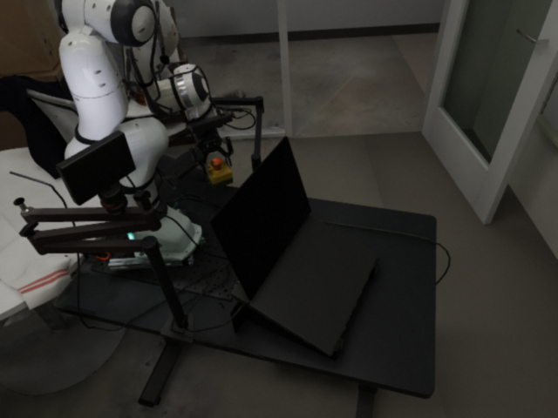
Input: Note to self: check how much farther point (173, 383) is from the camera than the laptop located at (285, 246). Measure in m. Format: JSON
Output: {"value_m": 0.64}
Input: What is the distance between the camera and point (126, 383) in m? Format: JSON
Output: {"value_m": 1.78}
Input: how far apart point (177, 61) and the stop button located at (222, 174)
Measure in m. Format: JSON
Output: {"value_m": 1.47}
